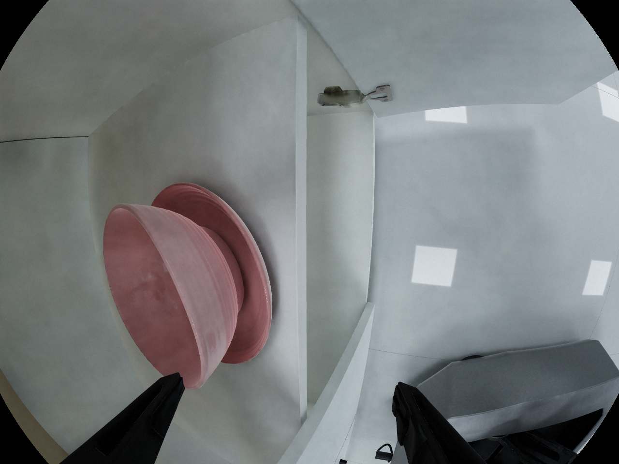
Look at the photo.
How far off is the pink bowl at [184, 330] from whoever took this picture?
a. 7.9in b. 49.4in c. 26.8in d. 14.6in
a.
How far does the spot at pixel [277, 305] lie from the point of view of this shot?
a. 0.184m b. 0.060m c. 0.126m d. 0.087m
a.
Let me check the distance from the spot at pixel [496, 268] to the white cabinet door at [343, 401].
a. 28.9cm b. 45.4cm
b.
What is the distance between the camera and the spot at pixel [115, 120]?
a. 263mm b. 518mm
a.
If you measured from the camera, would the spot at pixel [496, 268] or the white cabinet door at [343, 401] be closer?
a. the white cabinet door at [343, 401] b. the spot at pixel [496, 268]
a.
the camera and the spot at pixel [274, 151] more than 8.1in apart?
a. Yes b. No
b.
